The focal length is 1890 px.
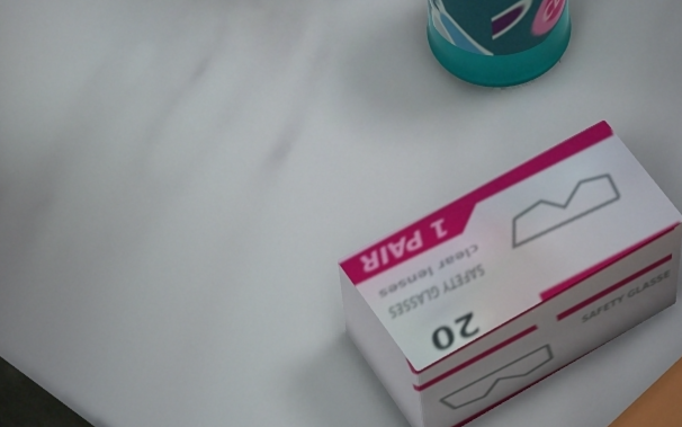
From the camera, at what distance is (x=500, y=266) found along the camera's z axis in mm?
719

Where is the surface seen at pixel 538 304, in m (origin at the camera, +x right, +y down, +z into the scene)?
(0.074, 0.034, 0.709)

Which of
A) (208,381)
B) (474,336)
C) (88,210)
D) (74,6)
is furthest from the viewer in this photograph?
(74,6)

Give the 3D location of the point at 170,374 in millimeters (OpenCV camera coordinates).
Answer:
(-70, 66, 775)

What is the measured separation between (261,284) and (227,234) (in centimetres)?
3.0

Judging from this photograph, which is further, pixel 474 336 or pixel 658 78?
pixel 658 78

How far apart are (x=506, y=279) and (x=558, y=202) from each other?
41 mm

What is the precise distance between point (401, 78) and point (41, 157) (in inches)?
6.50

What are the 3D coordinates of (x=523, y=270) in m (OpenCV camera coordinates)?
(0.069, 0.022, 0.717)

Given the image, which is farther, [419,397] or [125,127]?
[125,127]

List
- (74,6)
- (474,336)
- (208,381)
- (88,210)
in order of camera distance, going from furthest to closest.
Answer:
(74,6)
(88,210)
(208,381)
(474,336)

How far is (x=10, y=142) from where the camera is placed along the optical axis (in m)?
0.851

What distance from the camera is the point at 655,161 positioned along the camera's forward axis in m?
0.813

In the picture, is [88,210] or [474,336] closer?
[474,336]

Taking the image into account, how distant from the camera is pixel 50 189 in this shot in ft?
2.736

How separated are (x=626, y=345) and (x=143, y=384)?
19.7 cm

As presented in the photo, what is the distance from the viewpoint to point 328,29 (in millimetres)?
871

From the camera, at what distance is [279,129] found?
84.1 centimetres

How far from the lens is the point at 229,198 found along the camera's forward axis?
82.2cm

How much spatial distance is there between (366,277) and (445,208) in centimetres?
4.3

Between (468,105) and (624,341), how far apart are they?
13.7cm

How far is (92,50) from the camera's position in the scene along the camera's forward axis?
2.877 feet

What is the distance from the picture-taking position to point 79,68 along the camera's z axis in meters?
0.872
